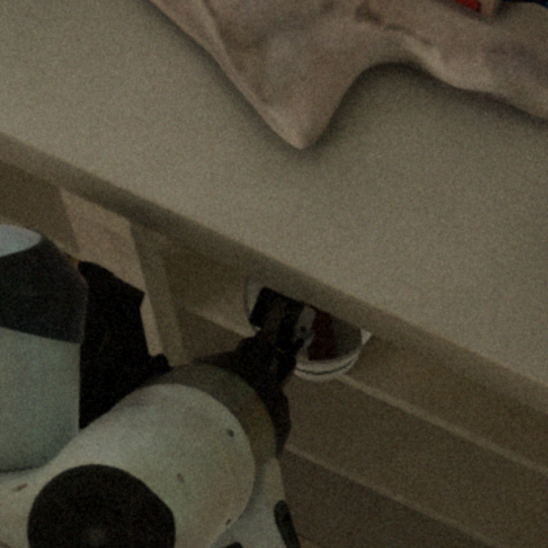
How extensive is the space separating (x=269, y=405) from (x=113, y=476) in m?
0.19

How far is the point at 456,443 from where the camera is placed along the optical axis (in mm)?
1948

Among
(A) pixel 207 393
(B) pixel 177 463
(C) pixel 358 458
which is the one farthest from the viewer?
(C) pixel 358 458

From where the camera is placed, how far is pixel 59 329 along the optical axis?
1.29m

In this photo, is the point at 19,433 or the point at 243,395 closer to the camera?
the point at 19,433

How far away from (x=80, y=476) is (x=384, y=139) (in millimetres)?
233

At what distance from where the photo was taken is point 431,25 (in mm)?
1274

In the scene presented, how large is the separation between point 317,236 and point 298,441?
67.2 cm

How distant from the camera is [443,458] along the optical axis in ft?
6.38

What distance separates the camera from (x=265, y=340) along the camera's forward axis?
1.47 m

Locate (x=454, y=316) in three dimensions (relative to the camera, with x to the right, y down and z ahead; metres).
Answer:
(0.089, 0.021, 1.282)

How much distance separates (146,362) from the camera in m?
1.41

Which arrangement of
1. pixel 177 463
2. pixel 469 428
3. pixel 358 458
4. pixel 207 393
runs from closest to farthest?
pixel 177 463, pixel 207 393, pixel 469 428, pixel 358 458

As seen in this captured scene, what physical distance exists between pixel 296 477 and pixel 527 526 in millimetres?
379

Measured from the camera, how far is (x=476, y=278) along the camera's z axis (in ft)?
4.22

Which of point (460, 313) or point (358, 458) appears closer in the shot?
point (460, 313)

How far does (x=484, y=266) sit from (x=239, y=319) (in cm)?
41.9

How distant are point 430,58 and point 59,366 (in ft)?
0.79

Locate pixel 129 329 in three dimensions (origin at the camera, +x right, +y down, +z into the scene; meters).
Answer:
(-0.079, 0.030, 1.406)

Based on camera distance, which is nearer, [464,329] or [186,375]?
[464,329]

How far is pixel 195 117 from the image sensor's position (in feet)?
4.32

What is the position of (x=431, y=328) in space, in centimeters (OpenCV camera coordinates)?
(7.8, 2.7, 128.1)

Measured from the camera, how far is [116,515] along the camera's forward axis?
4.070 feet
